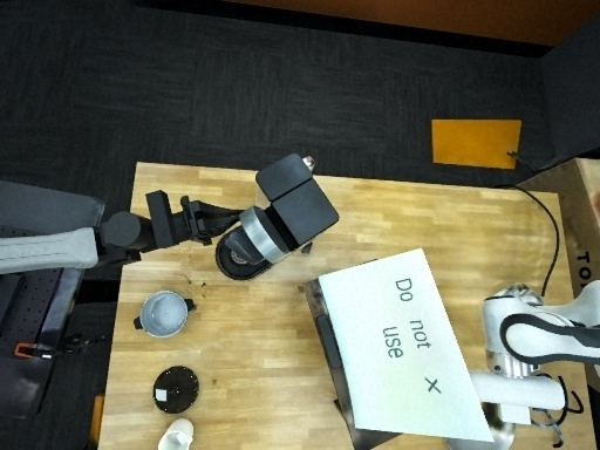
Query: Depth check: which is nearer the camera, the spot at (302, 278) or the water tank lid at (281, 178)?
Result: the water tank lid at (281, 178)
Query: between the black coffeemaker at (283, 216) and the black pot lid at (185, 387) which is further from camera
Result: the black pot lid
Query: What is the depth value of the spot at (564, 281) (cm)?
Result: about 110.6cm
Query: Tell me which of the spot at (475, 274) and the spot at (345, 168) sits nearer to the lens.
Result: the spot at (475, 274)
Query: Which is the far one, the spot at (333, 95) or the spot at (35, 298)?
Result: the spot at (333, 95)
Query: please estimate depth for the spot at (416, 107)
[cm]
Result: about 201.3cm
